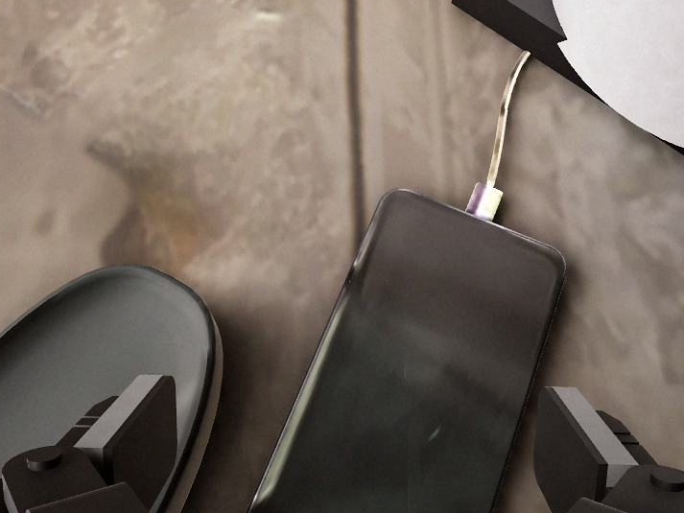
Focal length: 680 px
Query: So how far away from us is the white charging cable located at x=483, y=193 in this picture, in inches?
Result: Approximately 9.7in.
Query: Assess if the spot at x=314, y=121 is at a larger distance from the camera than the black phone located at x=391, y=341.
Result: yes
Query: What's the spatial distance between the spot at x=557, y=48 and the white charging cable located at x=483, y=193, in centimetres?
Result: About 6.8cm.
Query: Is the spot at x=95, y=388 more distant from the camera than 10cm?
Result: yes
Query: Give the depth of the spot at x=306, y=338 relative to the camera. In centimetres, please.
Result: About 23.3cm.
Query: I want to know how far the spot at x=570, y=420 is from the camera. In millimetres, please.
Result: The spot at x=570, y=420 sits about 126mm away.
